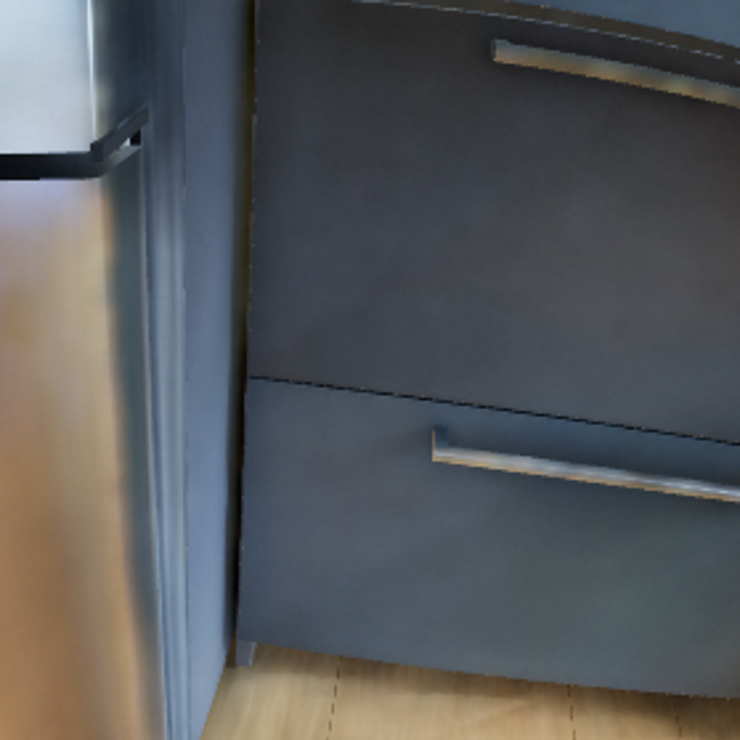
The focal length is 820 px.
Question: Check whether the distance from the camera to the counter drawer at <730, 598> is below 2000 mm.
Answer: Yes

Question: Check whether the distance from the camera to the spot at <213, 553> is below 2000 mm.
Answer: Yes

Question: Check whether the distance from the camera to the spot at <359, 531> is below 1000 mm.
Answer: Yes

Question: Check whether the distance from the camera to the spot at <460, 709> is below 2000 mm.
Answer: Yes

